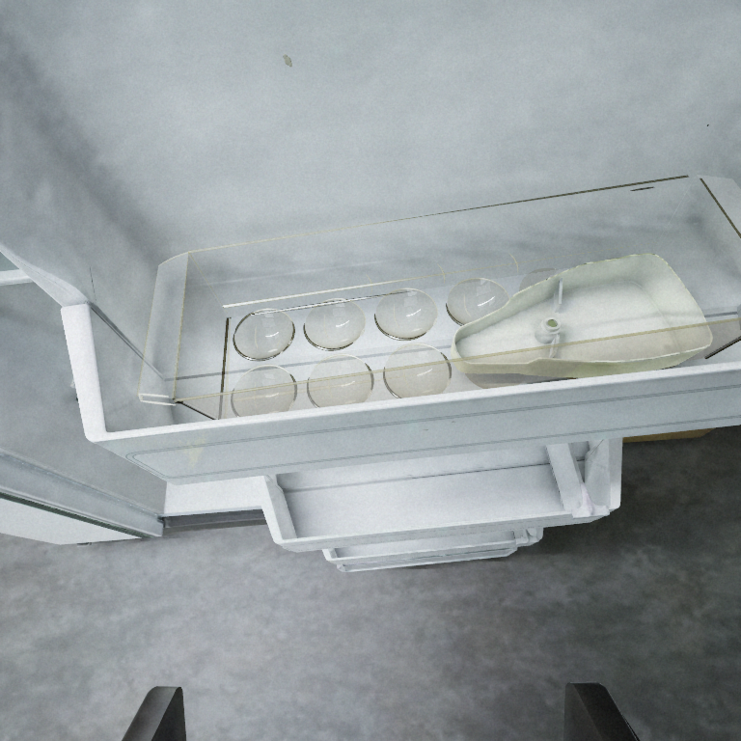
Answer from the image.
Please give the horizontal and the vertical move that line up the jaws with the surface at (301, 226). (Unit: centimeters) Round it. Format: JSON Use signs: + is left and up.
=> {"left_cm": 5, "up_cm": 15}
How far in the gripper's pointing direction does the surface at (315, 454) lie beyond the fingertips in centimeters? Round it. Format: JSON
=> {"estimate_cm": 15}
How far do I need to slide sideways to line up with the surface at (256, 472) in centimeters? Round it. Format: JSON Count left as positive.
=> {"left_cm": 7}
